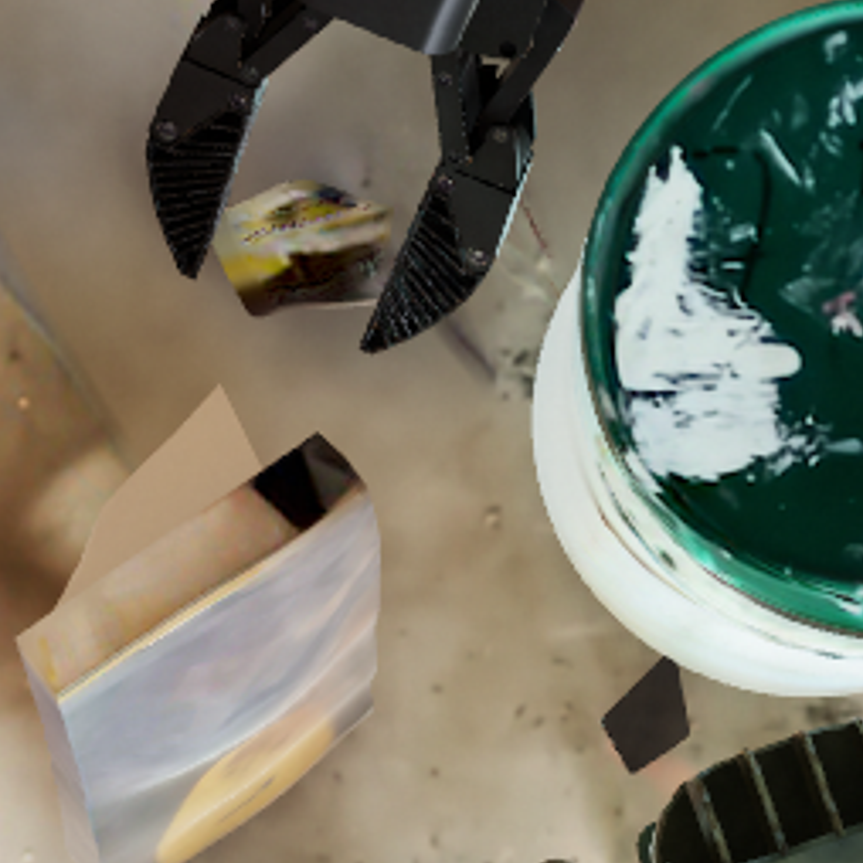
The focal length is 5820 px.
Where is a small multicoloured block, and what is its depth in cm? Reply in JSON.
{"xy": [263, 263], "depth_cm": 171.9}
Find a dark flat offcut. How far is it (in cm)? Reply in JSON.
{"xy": [654, 718], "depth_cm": 184.8}
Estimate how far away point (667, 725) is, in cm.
184.7
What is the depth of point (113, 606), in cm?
159.0
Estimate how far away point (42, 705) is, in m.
1.637
